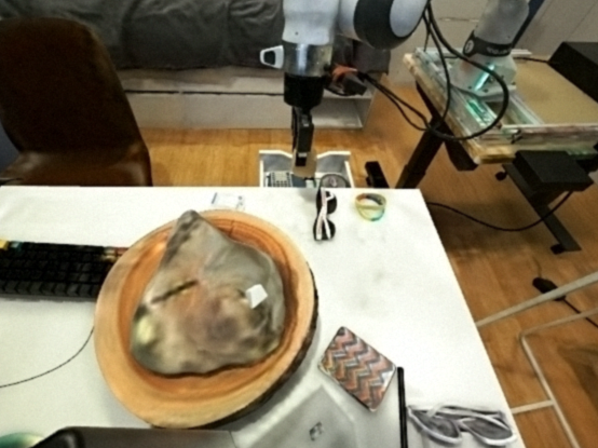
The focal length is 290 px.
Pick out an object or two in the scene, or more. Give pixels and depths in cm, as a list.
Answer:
- folded black sunglasses (324, 208): 64.1 cm
- keyboard (56, 263): 50.8 cm
- zigzag patterned case (341, 362): 48.2 cm
- light tan block (307, 171): 62.7 cm
- white sunglasses (481, 429): 44.2 cm

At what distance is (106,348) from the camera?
1.368 feet

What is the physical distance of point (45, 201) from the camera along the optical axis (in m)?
0.622

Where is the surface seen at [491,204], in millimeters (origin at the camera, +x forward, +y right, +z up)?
(1774, 1148, 120)

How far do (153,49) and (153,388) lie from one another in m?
1.624

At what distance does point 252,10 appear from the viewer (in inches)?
54.49

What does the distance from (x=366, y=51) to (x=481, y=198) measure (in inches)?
43.51

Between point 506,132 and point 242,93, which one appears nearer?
point 506,132

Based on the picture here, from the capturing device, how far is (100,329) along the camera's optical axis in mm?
430

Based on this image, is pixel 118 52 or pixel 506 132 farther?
pixel 118 52

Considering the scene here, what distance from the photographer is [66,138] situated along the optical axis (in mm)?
1045

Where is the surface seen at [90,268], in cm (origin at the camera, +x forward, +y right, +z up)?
(51.1, -36.8, -7.7)

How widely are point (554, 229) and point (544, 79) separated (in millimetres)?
813

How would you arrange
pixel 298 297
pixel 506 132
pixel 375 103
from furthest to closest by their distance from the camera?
pixel 375 103 > pixel 506 132 > pixel 298 297

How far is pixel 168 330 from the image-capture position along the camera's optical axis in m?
0.397

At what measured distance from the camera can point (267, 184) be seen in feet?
3.353

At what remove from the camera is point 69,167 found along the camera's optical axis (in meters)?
1.059

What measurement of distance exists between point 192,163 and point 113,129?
693 millimetres
